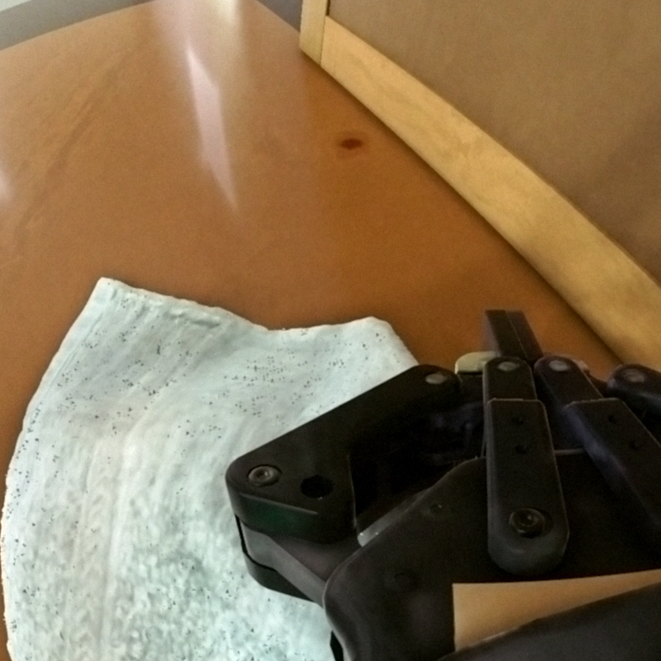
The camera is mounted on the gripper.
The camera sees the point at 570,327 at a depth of 21.7 cm.
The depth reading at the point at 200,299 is 23.2 cm.
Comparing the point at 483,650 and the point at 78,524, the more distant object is the point at 78,524.
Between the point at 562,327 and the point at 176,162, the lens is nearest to the point at 562,327.
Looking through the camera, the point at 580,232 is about 20.1 cm away.
